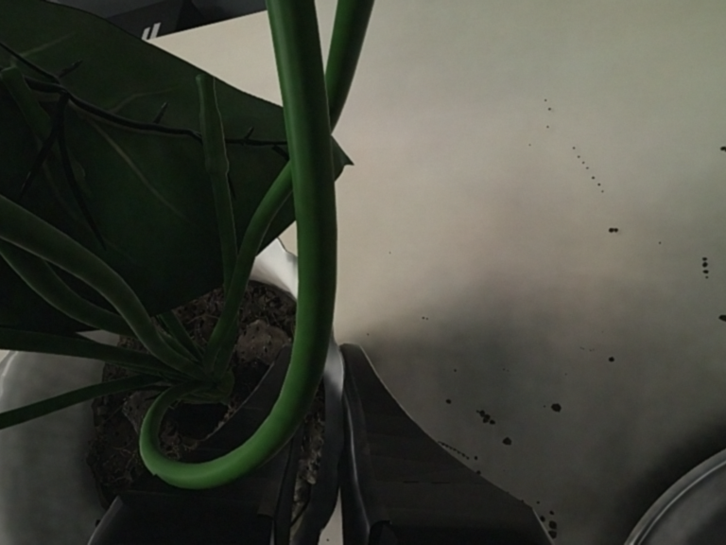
the green plant at (155, 165) distance to camera = 8.5 cm.
point (170, 84) distance from viewpoint = 10.5 cm.
point (555, 19) distance from lens = 23.5 cm.
